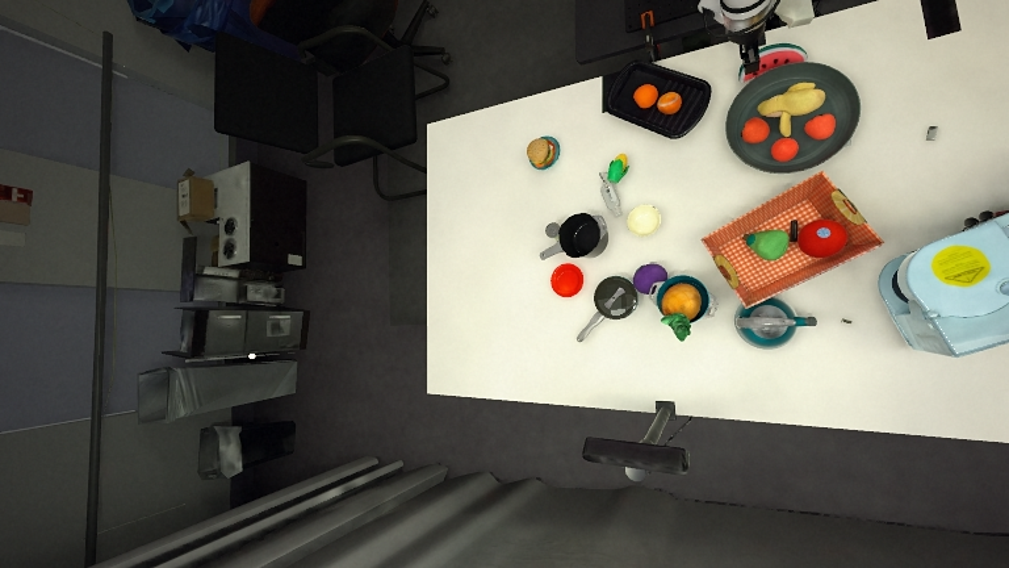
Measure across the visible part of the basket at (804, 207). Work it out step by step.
True size ~ 18.0 cm
Edge pixels: (769, 200), (813, 277)
Size in pixels = sqrt((813 - 769)**2 + (277 - 200)**2) = 89 px
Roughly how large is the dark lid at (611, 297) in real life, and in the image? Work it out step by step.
True size ~ 10.9 cm
Edge pixels: (593, 297), (637, 297)
Size in pixels = 637 - 593 = 44 px
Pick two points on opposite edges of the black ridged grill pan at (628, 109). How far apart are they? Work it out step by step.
True size ~ 25.6 cm
Edge pixels: (613, 79), (702, 115)
Size in pixels = sqrt((702 - 613)**2 + (115 - 79)**2) = 96 px
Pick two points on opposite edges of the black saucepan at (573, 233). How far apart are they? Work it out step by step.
True size ~ 11.5 cm
Edge pixels: (573, 214), (574, 257)
Size in pixels = sqrt((574 - 573)**2 + (257 - 214)**2) = 43 px
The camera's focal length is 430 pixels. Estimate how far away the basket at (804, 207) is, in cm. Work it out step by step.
Depth = focal length * true size / size in pixels = 430 * 18.0 / 89 = 87.0 cm
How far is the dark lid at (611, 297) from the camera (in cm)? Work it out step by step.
Depth = focal length * true size / size in pixels = 430 * 10.9 / 44 = 106.5 cm
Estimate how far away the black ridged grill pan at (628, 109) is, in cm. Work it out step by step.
Depth = focal length * true size / size in pixels = 430 * 25.6 / 96 = 114.7 cm
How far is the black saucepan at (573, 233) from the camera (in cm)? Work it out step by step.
Depth = focal length * true size / size in pixels = 430 * 11.5 / 43 = 115.0 cm
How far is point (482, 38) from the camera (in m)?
2.331
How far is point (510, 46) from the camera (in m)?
2.245
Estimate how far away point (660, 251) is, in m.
1.092
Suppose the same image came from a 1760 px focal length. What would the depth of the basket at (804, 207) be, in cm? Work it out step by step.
Depth = focal length * true size / size in pixels = 1760 * 18.0 / 89 = 356.0 cm
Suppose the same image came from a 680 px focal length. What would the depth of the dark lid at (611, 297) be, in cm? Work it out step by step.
Depth = focal length * true size / size in pixels = 680 * 10.9 / 44 = 168.5 cm
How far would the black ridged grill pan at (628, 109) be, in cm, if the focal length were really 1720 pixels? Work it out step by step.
Depth = focal length * true size / size in pixels = 1720 * 25.6 / 96 = 458.7 cm
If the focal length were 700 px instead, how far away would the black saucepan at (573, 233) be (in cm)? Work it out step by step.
Depth = focal length * true size / size in pixels = 700 * 11.5 / 43 = 187.2 cm
